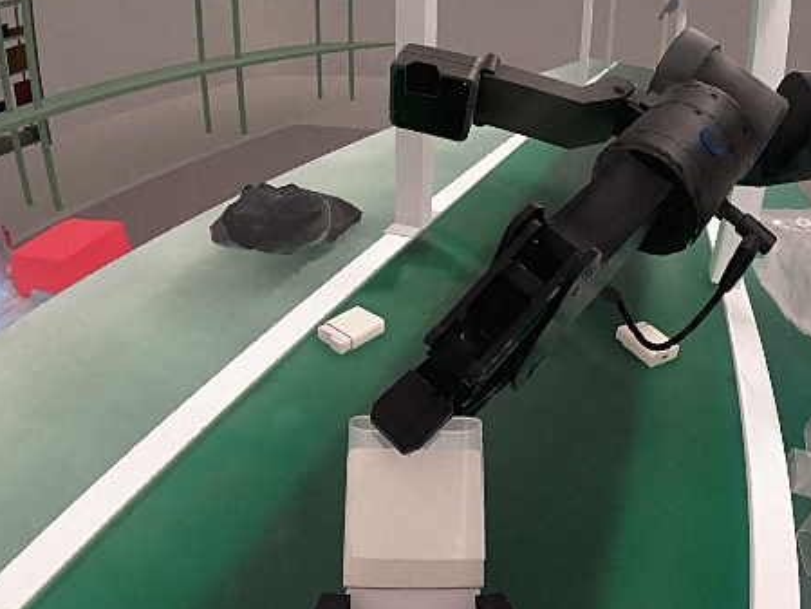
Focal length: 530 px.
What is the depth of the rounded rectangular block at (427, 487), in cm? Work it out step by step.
Real size ≈ 4.0 cm
Opposite edges: (346, 487), (483, 487)
Apparent size = 483 − 346 = 137 px
Distance from the camera = focal length × real size ÷ apparent size = 530 × 4.0 ÷ 137 = 15.5 cm
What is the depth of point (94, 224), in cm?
144.4
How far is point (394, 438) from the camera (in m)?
0.147
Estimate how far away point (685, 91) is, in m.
0.213
